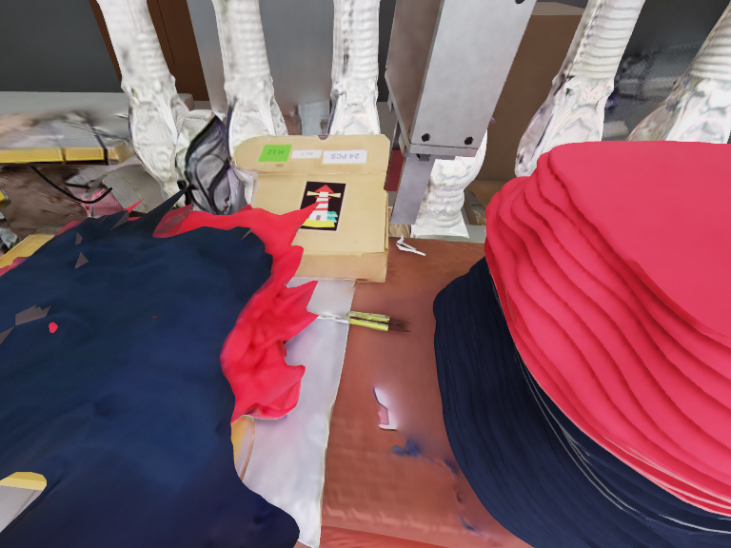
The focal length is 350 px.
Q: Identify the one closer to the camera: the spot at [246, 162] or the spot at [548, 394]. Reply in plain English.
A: Weighing the spot at [246, 162] against the spot at [548, 394] for camera distance, the nearer is the spot at [548, 394].
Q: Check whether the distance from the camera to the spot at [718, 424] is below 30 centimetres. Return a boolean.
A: true
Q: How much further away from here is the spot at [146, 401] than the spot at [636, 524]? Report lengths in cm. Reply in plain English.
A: In this image, the spot at [146, 401] is behind the spot at [636, 524] by roughly 5.8 centimetres.
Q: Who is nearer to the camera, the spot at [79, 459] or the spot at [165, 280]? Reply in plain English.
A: Of the spot at [79, 459] and the spot at [165, 280], nearest the camera position is the spot at [79, 459].
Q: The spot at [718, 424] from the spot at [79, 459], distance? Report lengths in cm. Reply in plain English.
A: The estimated distance from the spot at [79, 459] to the spot at [718, 424] is 48.3 centimetres.
